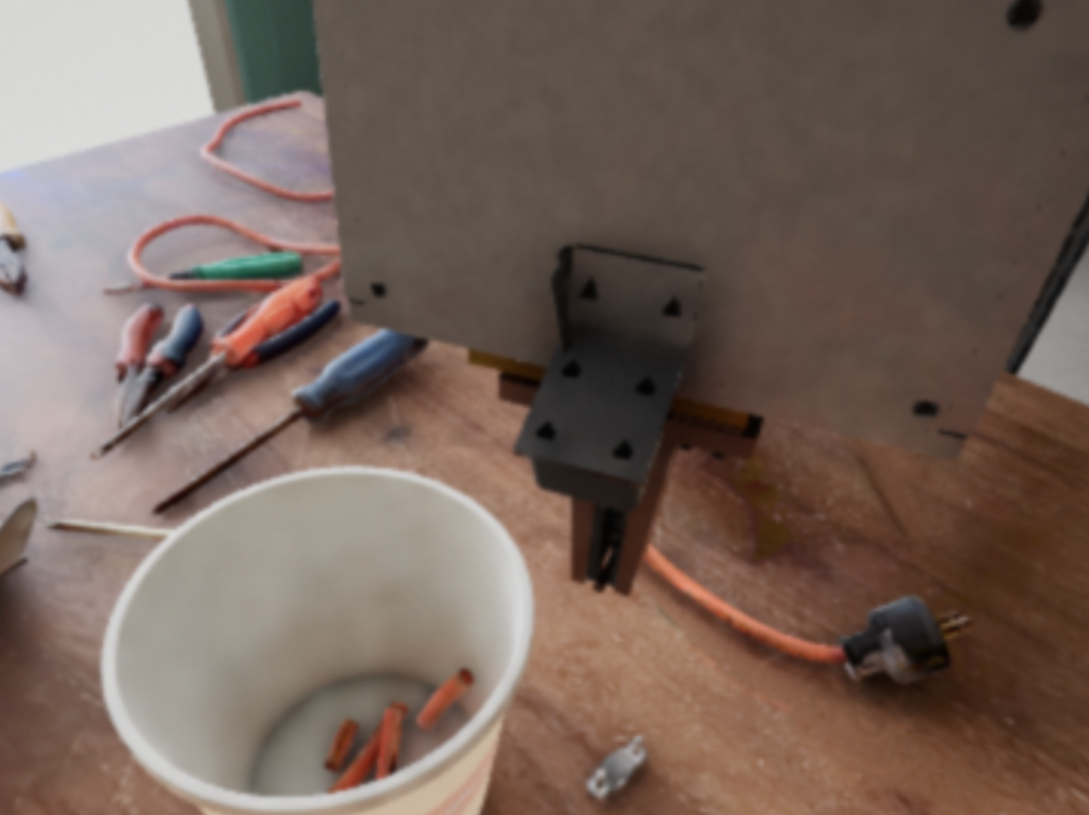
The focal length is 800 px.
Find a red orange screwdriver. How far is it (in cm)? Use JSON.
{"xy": [278, 314], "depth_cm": 56.6}
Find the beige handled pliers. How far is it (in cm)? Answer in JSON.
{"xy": [7, 238], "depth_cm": 65.6}
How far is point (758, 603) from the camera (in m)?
0.414
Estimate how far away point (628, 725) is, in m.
0.362
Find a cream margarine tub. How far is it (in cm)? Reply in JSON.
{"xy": [281, 558], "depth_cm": 31.8}
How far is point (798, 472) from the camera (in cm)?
48.8
